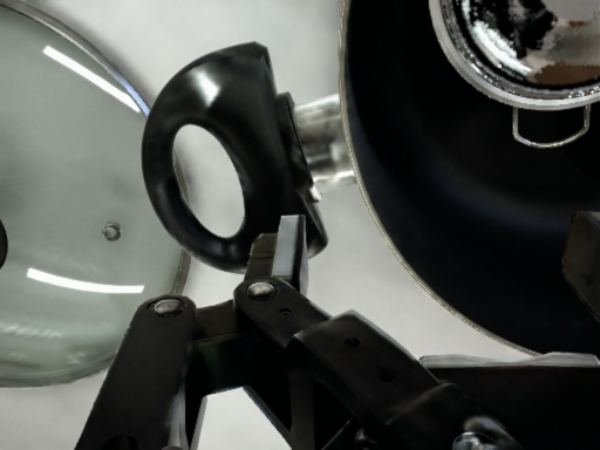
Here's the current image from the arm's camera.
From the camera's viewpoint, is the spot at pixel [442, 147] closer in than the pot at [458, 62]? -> no
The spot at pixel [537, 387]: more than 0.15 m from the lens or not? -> no
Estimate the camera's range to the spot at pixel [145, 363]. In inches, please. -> 3.8 in
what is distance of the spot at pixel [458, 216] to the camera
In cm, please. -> 29.3 cm
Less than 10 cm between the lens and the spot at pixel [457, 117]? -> no
